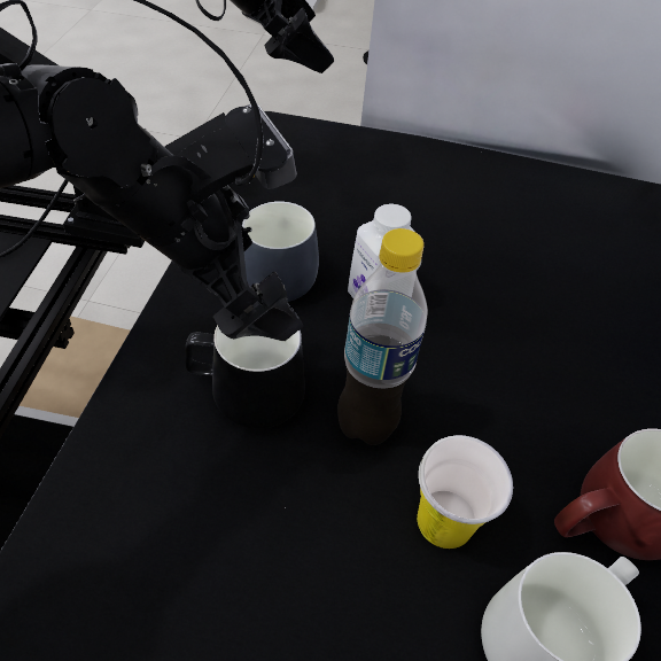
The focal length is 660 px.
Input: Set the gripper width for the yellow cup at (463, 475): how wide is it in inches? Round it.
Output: Approx. 3 in
